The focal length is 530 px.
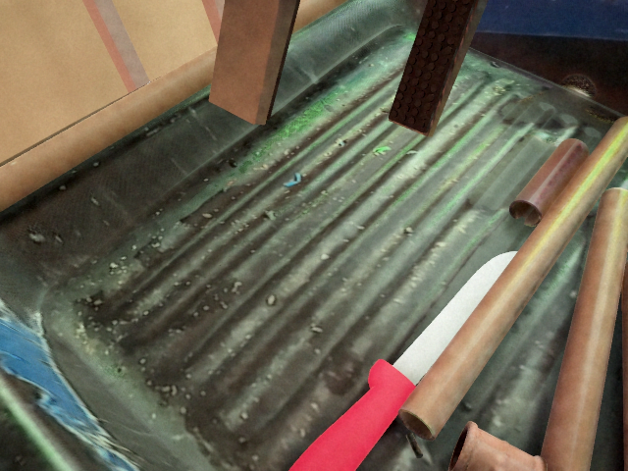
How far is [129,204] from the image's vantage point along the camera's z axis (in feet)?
1.093

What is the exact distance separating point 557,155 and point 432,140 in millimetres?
83

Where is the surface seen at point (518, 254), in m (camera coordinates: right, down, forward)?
(0.114, 0.011, 0.294)

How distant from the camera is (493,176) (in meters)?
0.354

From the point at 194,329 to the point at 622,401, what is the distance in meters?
0.218

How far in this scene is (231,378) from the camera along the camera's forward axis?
26.7cm

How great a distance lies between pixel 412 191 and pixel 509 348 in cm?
11.7

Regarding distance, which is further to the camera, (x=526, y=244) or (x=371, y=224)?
(x=371, y=224)

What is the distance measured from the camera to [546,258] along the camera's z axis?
28.9 cm

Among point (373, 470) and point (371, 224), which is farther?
point (371, 224)

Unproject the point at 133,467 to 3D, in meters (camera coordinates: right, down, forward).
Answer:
(-0.067, 0.087, 0.197)

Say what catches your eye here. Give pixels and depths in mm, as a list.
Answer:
- long brown pipe (30, 168): 291 mm
- short reddish pipe (572, 155): 341 mm
- pink ladder (104, 24): 867 mm

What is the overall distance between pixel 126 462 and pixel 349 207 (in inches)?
7.67

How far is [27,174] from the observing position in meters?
0.290

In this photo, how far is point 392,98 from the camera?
410 millimetres

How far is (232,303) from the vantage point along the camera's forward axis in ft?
0.960

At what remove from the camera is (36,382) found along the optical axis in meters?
0.212

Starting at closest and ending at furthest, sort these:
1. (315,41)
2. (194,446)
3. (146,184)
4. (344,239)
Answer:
(194,446), (344,239), (146,184), (315,41)
